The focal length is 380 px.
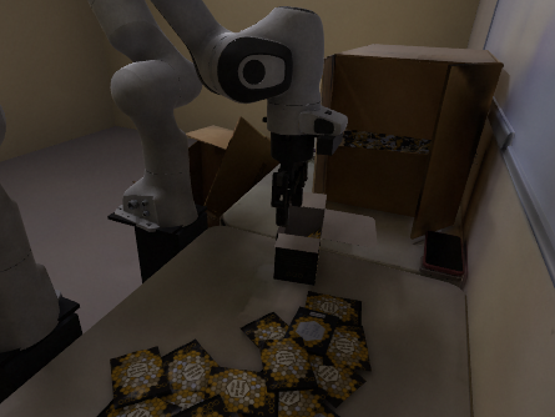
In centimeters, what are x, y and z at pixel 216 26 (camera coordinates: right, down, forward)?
(-9.9, -28.5, 62.2)

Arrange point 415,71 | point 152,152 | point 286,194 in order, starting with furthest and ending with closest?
point 415,71, point 152,152, point 286,194

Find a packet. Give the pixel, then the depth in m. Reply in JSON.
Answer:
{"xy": [147, 372], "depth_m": 0.543}

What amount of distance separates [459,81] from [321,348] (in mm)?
602

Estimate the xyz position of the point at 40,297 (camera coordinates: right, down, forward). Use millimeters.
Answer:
(-392, 151, 597)

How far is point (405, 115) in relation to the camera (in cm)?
99.0

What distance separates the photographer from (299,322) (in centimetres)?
66.7

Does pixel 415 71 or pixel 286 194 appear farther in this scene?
pixel 415 71

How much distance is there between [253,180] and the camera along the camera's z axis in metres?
1.458

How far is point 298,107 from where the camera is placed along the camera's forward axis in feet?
1.970

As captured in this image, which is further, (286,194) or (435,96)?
(435,96)

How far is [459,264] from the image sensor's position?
84.6 centimetres

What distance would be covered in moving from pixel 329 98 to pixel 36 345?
84.5cm

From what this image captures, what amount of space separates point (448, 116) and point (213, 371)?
0.691m

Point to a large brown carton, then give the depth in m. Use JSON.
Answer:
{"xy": [443, 111], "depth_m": 0.824}

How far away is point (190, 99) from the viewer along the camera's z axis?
91.1cm

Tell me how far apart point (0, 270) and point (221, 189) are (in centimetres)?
83.1

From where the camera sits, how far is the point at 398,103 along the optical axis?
3.239 ft

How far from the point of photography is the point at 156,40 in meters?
0.834
